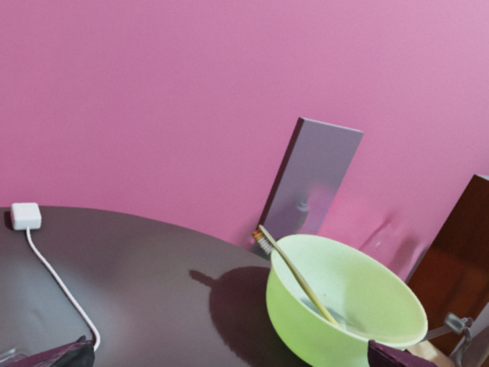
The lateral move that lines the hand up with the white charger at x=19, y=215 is twenty-eight centimetres to the left.
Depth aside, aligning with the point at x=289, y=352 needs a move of six centimetres to the right and nineteen centimetres down.
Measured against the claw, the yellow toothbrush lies right.
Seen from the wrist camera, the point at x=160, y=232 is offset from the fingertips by thirteen centimetres to the left.
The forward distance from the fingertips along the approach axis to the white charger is thirty-two centimetres.
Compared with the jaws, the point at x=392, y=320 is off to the right.
